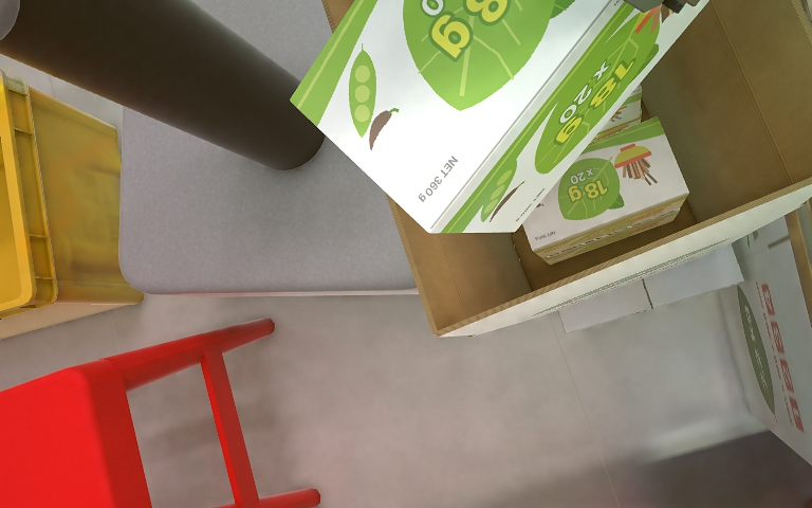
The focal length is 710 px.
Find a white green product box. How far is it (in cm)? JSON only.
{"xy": [631, 232], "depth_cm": 72.9}
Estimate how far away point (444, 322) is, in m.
0.390
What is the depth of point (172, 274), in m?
1.060
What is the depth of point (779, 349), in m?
0.703
